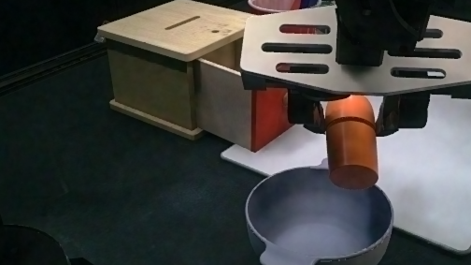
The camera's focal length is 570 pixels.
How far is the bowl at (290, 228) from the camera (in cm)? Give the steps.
Actual size ≈ 12.1 cm
Opposite edges: (251, 191), (380, 260)
Size in the image = √((380 − 251)² + (260 − 191)²) = 146 px
Depth = focal length × actual size / size in the image = 570 × 12.1 / 146 = 47.2 cm
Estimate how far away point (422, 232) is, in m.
0.500
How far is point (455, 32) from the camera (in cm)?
36.0
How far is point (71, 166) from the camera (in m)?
0.615
